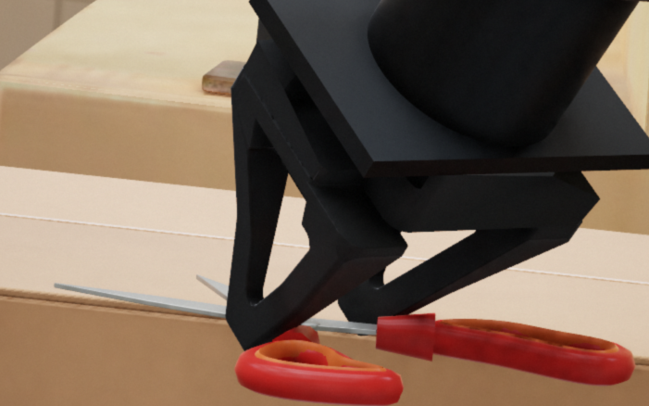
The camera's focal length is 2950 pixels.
**Question:** Quick one: depth of the scissors at pixel (474, 340)? I need it in cm. Round it. Just the number.
**Answer:** 83

**Question:** Quick one: depth of point (504, 256)? I need it in cm. Round it. Just the number.
**Answer:** 81

**Question:** Quick one: depth of point (503, 278)? I need it in cm. Round it. Just the number.
**Answer:** 104

**Question:** Quick one: depth of point (194, 307)? I need it in cm. Round it. Just the number.
**Answer:** 85

**Question:** Quick one: depth of point (310, 388)? I need it in cm. Round it. Just the number.
**Answer:** 76

**Question:** Quick one: depth of point (572, 359)? I need it in cm. Round it. Just the number.
**Answer:** 81

**Question:** What's the straight distance from point (220, 237) over to the scissors at pixel (474, 340)? I need it in cm. Round it. Just the number.
**Answer:** 25

**Question:** From the camera, how far is point (220, 237)? I need it in cm. Round it. Just the number.
**Answer:** 106

